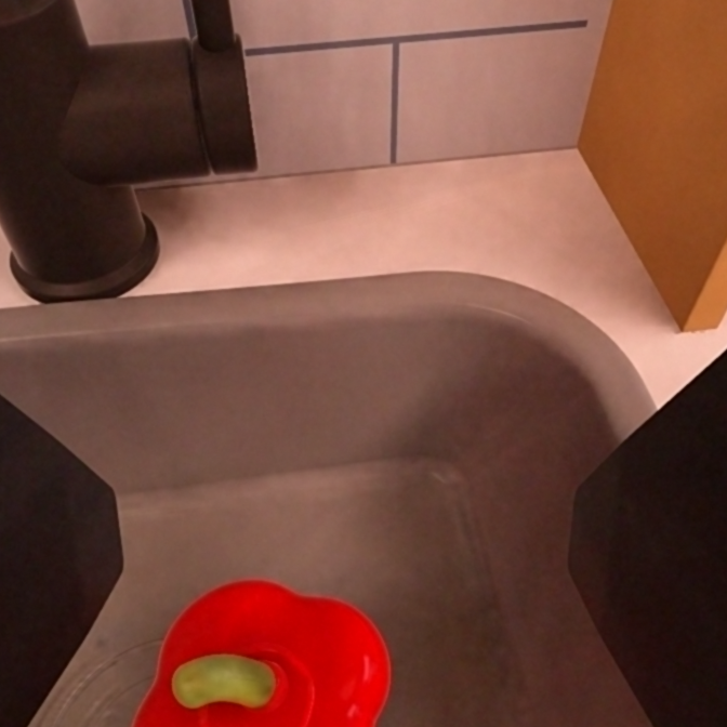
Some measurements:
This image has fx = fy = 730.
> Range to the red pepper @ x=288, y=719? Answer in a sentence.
The distance between the lens and the red pepper @ x=288, y=719 is 4.8 inches.
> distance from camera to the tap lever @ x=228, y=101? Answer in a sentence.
The camera depth at the tap lever @ x=228, y=101 is 6.0 inches.
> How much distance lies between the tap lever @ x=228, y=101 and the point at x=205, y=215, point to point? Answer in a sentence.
From the tap lever @ x=228, y=101 to the point at x=205, y=215 it is 2.1 inches.
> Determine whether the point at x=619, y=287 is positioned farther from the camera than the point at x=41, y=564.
Yes.
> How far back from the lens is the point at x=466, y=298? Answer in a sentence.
The point at x=466, y=298 is at a depth of 6.8 inches.
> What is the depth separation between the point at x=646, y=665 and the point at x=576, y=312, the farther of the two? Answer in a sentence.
The distance from the camera to the point at x=576, y=312 exceeds that to the point at x=646, y=665 by 3.9 inches.
